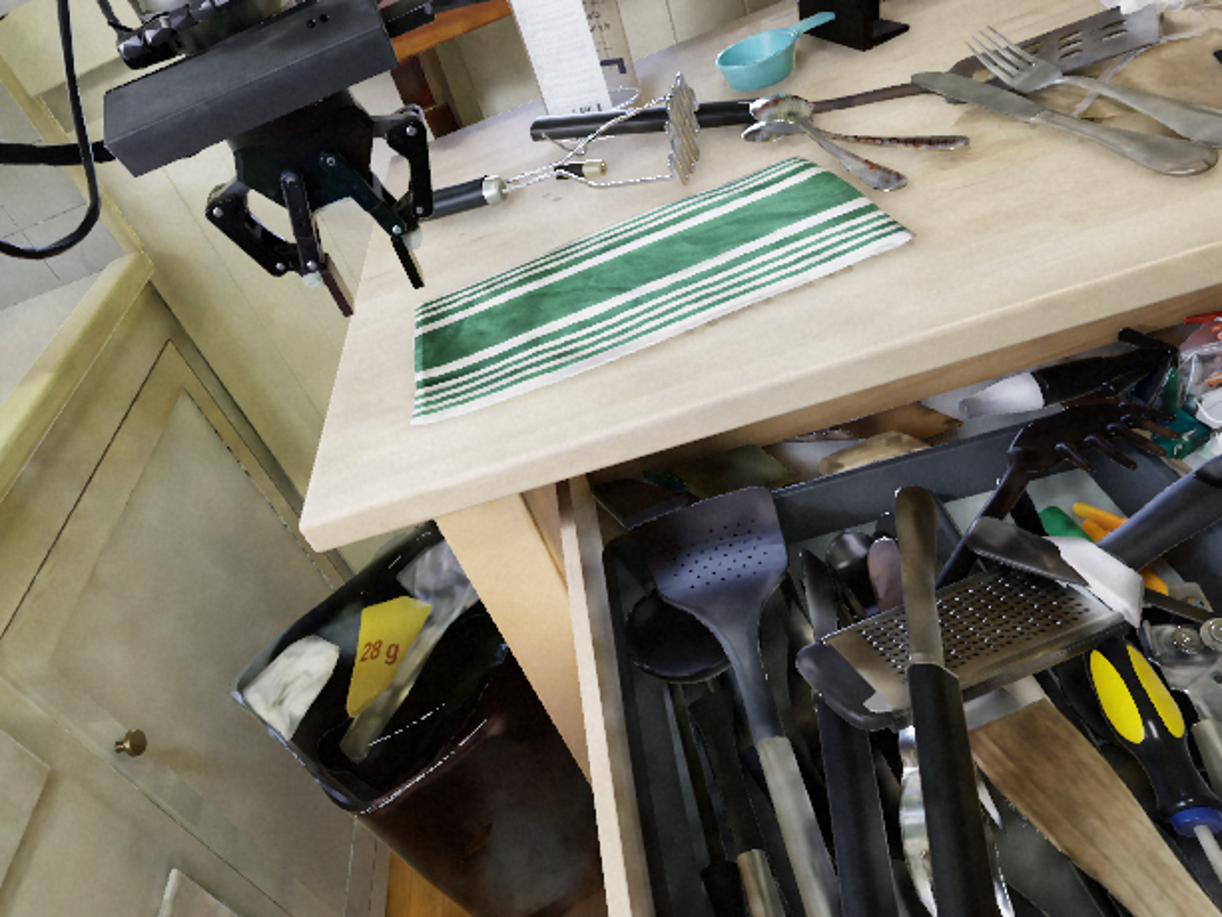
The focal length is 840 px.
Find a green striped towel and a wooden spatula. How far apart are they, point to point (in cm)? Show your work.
Green striped towel: at (684, 276), depth ~ 56.0 cm
Wooden spatula: at (1107, 830), depth ~ 37.6 cm
Difference across the image ~ 32.1 cm
Depth difference = 56.0 - 37.6 = 18.4 cm
Total distance = sqrt(difference across the image**2 + depth difference**2) = sqrt(32.1**2 + 18.4**2) = 37.0 cm
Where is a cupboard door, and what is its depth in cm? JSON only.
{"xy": [142, 425], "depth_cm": 106.6}
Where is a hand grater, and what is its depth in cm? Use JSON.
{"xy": [1041, 628], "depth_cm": 44.3}
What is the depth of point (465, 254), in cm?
73.0
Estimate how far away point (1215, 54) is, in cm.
51.6
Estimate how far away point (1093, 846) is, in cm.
37.3
